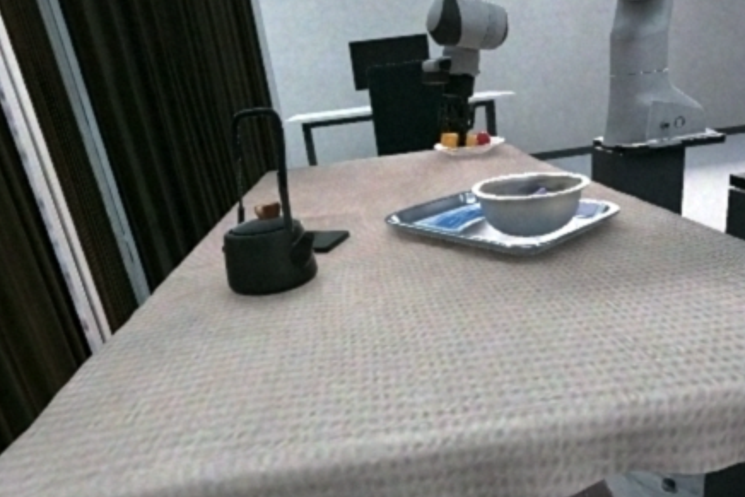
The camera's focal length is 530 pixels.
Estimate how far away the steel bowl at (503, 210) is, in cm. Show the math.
Actual span ≈ 10.9 cm
Opposite edges: (480, 204), (579, 204)
Span in the image = 579 - 480 = 99 px
Distance = focal length × actual span / span in the image = 530 × 10.9 / 99 = 58.4 cm
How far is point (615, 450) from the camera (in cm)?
31.7
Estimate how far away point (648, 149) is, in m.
1.051
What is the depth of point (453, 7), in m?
1.066
